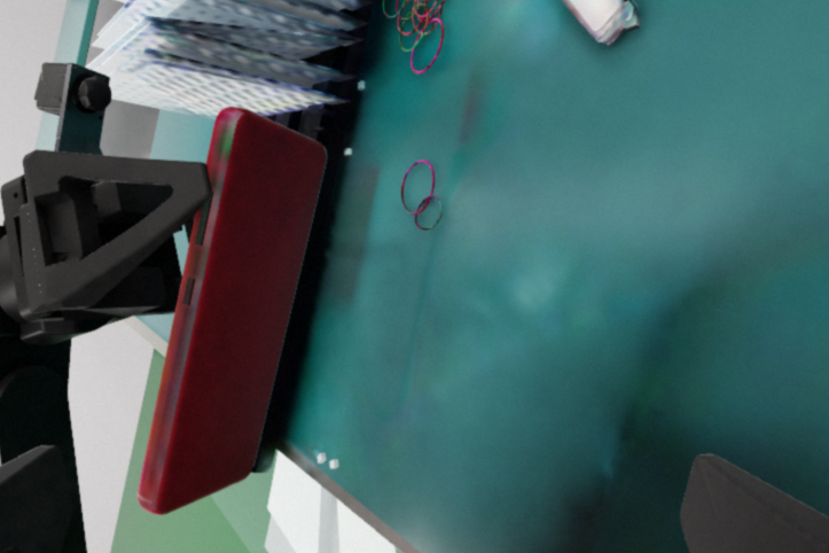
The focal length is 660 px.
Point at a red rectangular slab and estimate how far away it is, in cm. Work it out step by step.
Location: (236, 234)
Edge pixels: (195, 501), (274, 121)
Size in the image = sqrt((274 - 195)^2 + (501 - 121)^2) = 388 px
True size ≈ 16.9 cm
Depth = focal length * true size / size in the image = 660 * 16.9 / 388 = 28.7 cm
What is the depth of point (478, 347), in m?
0.31
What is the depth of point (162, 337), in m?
0.75
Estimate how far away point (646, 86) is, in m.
0.26
